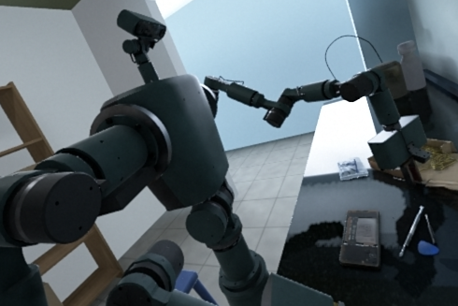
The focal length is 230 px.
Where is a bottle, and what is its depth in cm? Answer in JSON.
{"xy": [416, 82], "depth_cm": 119.3}
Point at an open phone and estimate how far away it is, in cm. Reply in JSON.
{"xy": [353, 253], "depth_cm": 47.6}
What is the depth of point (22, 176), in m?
0.25
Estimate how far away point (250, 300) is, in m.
0.66
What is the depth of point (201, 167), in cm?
53.8
